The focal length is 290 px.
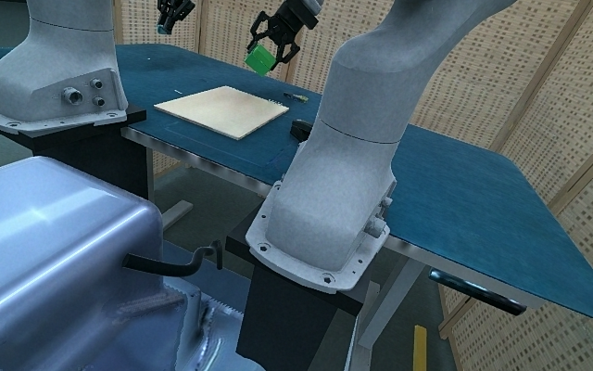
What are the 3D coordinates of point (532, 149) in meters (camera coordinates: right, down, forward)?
(0.856, -0.130, 1.065)

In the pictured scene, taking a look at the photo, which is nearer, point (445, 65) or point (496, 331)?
point (496, 331)

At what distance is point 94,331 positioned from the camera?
0.295m

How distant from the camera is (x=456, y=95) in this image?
1227mm

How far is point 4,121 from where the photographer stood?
1.412 ft

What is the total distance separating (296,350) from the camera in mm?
506

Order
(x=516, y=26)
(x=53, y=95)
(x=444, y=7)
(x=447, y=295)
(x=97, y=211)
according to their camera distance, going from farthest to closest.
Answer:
(x=447, y=295) > (x=516, y=26) > (x=53, y=95) > (x=97, y=211) > (x=444, y=7)

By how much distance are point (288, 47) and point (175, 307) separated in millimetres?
1211

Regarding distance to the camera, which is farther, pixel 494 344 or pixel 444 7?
pixel 494 344

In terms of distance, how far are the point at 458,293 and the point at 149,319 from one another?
121.8cm

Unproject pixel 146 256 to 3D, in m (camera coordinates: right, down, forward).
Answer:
(-0.180, 0.085, 0.353)

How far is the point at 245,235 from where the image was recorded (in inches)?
13.88

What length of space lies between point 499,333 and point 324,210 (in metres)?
0.957

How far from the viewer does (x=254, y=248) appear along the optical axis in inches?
13.16

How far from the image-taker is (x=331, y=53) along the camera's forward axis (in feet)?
4.213

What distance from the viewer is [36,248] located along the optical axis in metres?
0.265
